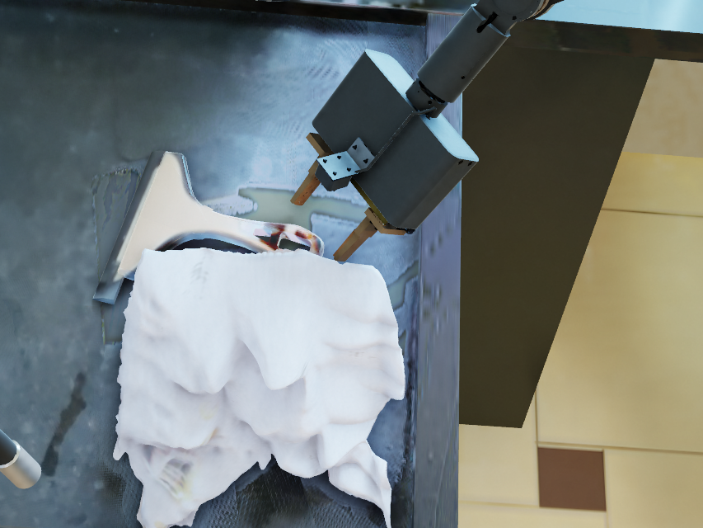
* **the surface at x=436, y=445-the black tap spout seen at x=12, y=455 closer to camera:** black tap spout seen at x=12, y=455
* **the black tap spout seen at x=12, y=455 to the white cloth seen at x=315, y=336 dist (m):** 0.29
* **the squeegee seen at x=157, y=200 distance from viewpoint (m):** 1.38
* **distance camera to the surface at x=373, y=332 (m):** 1.29
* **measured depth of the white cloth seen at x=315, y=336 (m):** 1.27
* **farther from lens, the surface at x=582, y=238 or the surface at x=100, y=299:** surface at x=582, y=238
